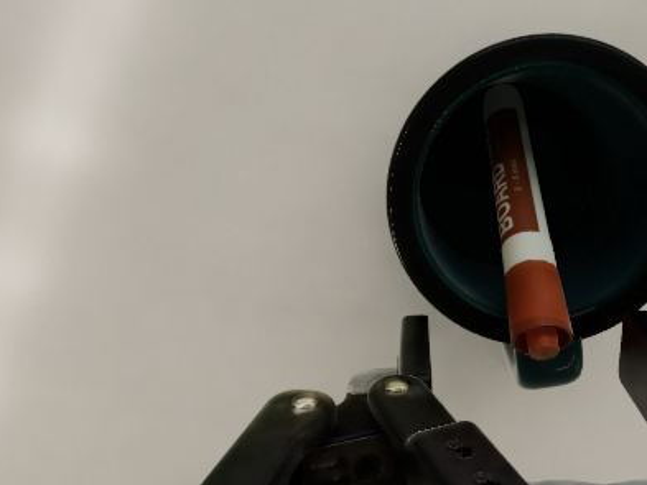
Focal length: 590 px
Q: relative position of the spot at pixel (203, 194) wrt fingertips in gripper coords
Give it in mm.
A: left: 134; up: 13; forward: 131
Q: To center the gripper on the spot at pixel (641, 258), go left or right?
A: right
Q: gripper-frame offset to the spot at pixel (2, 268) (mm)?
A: left: 241; down: 25; forward: 129
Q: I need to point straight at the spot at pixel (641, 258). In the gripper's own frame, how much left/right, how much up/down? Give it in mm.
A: right: 47; up: 11
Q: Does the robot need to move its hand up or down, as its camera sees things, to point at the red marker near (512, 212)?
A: up
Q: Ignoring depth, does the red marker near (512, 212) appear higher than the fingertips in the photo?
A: yes
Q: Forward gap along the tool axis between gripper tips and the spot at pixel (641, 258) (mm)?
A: 39
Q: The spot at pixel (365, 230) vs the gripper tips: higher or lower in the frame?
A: higher
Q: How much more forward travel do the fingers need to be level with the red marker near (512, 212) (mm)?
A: 52
